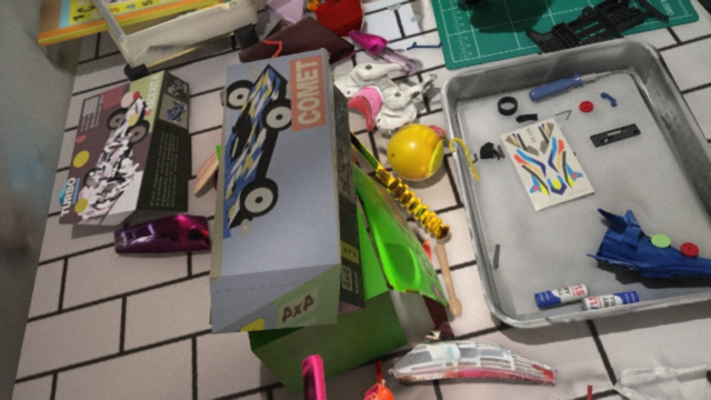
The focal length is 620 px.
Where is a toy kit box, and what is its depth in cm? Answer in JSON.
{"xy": [128, 178], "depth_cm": 72.9}
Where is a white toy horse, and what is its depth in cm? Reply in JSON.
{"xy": [387, 103], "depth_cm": 71.2}
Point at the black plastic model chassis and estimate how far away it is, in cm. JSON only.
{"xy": [559, 36], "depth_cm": 75.6}
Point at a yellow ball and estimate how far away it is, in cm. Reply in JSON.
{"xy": [427, 151], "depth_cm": 64.8}
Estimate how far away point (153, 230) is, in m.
0.702
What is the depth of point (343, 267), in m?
0.477
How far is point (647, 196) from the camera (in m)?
0.625
